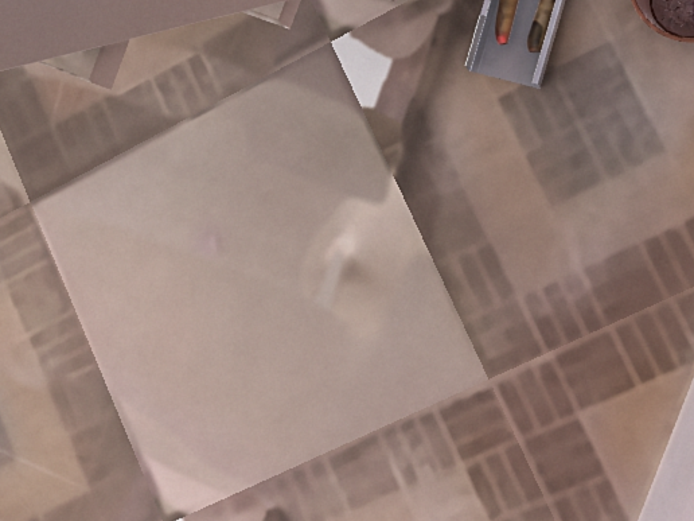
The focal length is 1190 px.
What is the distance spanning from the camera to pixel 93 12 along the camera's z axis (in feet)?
2.016

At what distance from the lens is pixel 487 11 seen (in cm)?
126.8

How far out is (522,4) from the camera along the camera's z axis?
1.260 m

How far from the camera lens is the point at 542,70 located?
1.232 m

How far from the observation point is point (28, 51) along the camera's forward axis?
0.575 m

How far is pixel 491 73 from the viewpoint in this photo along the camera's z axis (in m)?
1.267

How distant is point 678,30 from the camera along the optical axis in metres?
1.216
